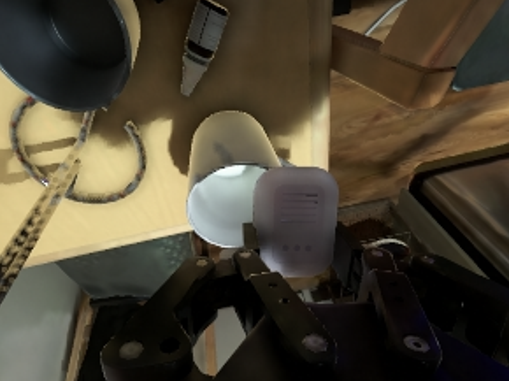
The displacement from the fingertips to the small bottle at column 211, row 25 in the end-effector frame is 5.0 centimetres to the left, 12.7 centimetres up and 12.5 centimetres forward.
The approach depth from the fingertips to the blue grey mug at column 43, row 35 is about 12.0 centimetres.
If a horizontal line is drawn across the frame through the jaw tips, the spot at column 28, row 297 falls below it.
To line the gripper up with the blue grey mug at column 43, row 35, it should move 18.3 centimetres to the left and 11.9 centimetres up.
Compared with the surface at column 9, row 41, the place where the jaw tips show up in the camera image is lower.
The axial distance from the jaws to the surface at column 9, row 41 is 7.6 centimetres.
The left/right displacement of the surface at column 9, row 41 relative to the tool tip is 18.3 centimetres to the left.
